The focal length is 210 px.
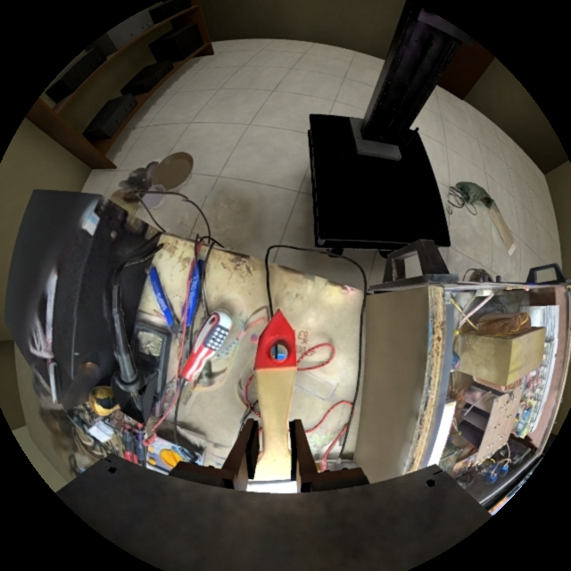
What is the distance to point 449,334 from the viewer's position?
133mm

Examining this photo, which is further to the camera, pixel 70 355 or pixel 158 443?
pixel 158 443

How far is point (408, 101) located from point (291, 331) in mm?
713

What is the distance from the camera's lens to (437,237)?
0.566 meters

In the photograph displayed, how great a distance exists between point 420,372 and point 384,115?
27.95 inches

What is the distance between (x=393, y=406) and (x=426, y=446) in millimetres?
57

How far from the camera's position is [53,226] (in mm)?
154

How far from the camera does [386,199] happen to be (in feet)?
1.901

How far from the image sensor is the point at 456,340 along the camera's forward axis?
0.820 ft

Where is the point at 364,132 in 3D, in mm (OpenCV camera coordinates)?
(255, -494, 534)

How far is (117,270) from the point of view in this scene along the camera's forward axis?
17.9cm

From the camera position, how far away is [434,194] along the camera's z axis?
58.1cm

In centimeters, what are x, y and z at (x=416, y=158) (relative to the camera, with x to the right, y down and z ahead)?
(48.9, -47.5, 59.6)

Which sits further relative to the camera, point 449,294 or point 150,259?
point 150,259

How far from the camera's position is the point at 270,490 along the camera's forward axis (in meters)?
0.113

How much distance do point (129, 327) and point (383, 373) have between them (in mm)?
358
